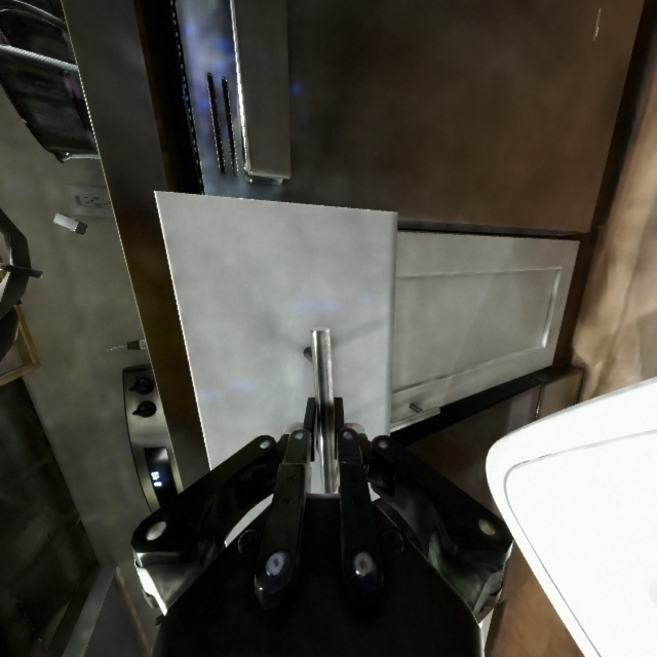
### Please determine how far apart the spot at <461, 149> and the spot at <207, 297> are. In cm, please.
The distance is about 37.7cm.

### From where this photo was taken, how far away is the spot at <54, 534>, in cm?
64.5cm.

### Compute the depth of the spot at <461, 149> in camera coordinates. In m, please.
The spot at <461, 149> sits about 0.299m away.

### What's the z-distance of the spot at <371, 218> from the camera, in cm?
Estimated at 17.0cm.

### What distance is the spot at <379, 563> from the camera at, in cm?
I'd estimate 6.4cm.

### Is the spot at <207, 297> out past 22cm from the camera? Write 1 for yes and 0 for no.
0

